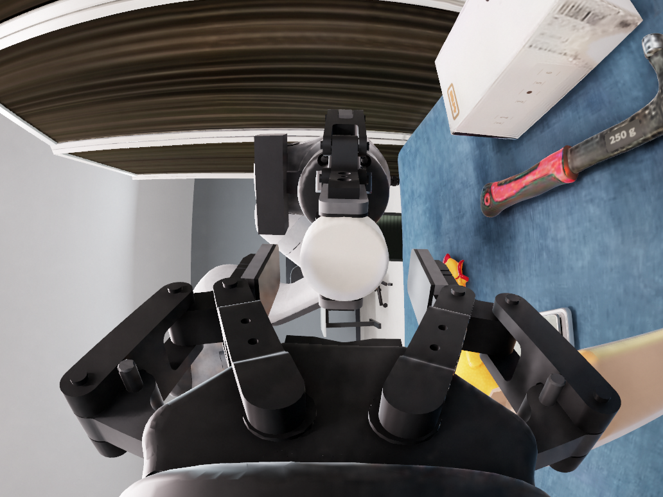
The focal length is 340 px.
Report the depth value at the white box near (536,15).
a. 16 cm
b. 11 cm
a.
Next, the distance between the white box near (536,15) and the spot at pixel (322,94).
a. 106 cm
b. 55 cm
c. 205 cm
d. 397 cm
b.
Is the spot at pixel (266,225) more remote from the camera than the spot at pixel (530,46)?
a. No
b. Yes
b.
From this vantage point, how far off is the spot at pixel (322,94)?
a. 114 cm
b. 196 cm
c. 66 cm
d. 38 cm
c.
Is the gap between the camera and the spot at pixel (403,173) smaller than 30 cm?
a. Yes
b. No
b.
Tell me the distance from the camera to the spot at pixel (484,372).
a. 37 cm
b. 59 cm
a.
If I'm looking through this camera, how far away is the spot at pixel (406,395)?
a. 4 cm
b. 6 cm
b.
